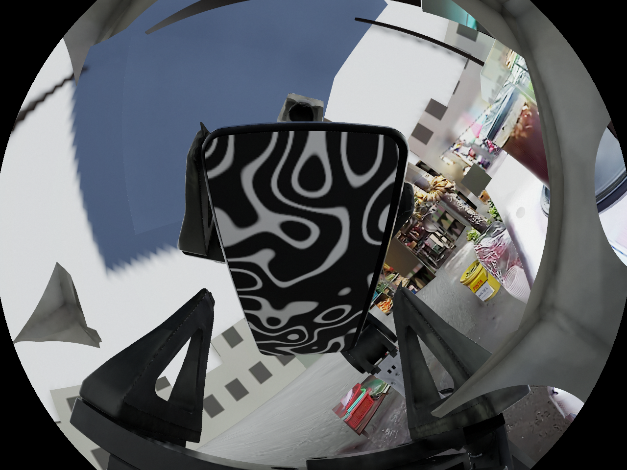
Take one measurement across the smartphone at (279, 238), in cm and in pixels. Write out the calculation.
True size ≈ 7.0 cm
Edge pixels: (219, 240), (391, 235)
Size in the image = √((391 − 219)² + (240 − 235)²) = 172 px
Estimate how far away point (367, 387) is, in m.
1.425
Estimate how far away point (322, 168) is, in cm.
6.9
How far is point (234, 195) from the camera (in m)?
0.072
